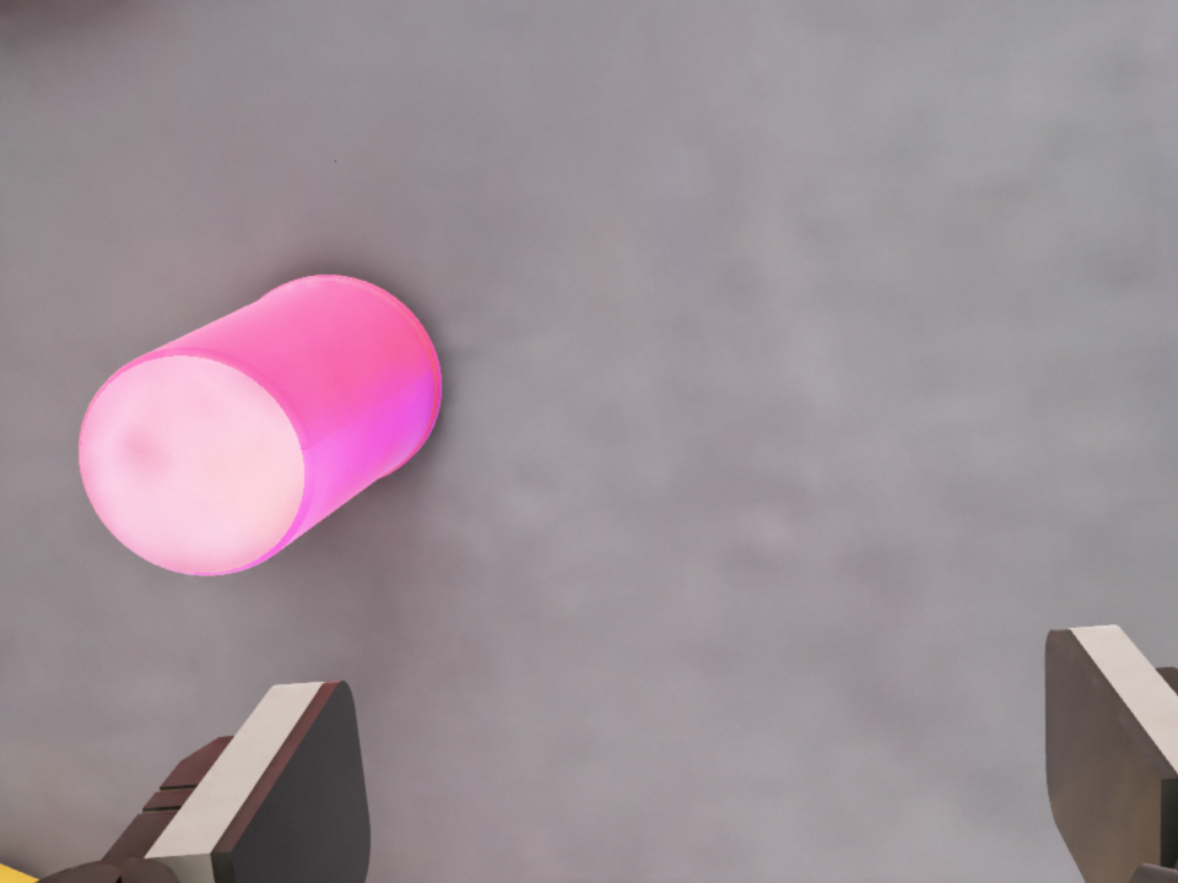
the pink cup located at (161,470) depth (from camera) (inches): 6.6
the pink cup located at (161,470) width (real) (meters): 0.029
